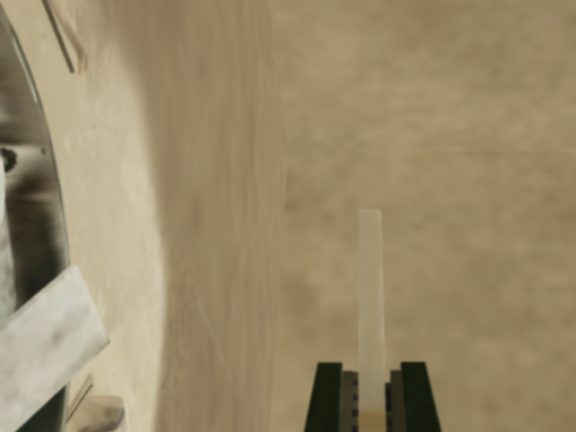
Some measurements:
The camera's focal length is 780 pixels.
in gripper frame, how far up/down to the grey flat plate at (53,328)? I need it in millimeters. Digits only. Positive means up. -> -78
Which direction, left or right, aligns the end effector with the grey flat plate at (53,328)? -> left
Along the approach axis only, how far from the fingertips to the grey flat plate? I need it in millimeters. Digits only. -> 148
